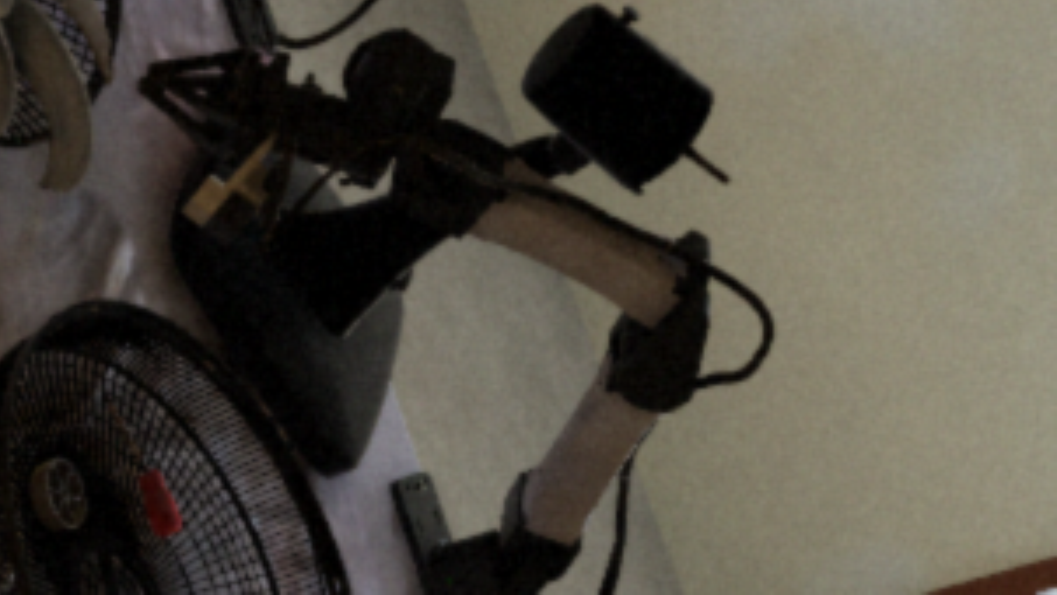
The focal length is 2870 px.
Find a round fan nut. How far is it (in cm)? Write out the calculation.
Location: (68, 498)
Edge pixels: (51, 462), (64, 527)
Apparent size = sqrt((64 - 51)^2 + (527 - 462)^2) = 66 px
Real size: about 5.0 cm
Depth = focal length * real size / apparent size = 2870 * 5.0 / 66 = 217.4 cm
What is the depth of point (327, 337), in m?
2.520
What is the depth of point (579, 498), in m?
2.487
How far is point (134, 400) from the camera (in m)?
2.249
